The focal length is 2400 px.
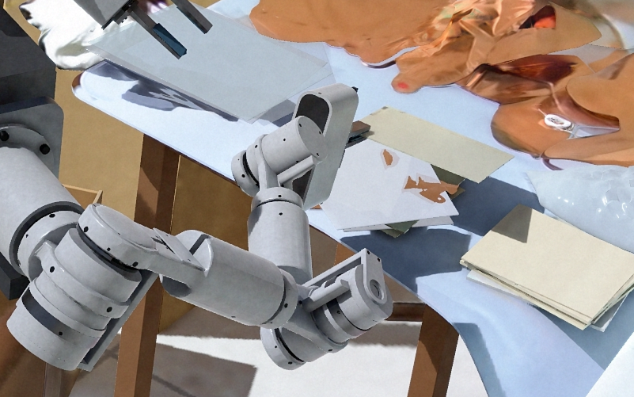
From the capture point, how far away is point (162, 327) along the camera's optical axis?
4045 millimetres

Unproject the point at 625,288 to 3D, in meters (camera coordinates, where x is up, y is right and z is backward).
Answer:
(-0.115, 0.399, -3.088)

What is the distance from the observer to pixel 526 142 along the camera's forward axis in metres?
3.377

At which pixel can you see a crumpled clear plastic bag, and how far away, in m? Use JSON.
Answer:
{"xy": [632, 222], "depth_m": 3.173}

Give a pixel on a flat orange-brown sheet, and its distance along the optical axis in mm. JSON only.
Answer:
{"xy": [407, 2], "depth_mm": 3655}

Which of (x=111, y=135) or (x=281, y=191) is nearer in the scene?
(x=281, y=191)

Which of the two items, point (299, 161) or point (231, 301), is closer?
point (231, 301)

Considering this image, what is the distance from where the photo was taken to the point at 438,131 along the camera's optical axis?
3227 millimetres

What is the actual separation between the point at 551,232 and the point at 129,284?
932 millimetres

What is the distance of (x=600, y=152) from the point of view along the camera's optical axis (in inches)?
131.49

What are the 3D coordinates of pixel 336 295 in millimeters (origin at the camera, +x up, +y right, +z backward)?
(-105, 21, -2584)

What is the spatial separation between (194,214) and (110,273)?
1.606m

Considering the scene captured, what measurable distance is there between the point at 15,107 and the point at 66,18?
128.2cm

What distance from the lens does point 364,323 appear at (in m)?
2.592

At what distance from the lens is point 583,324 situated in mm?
3026

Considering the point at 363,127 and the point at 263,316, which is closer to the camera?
the point at 263,316

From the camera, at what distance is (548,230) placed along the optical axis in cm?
316.8

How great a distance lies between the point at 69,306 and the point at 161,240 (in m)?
0.129

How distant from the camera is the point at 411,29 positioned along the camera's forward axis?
3.586m
